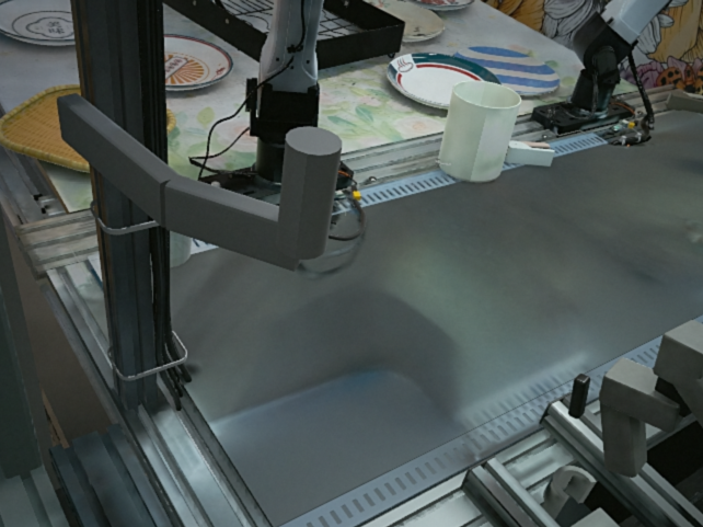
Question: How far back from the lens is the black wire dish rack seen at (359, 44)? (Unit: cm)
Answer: Roughly 119.1 centimeters.

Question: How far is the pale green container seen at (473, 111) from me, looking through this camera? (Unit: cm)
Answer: That's 93.1 centimeters.

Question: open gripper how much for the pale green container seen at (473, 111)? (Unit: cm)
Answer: Just about 9.0 centimeters.

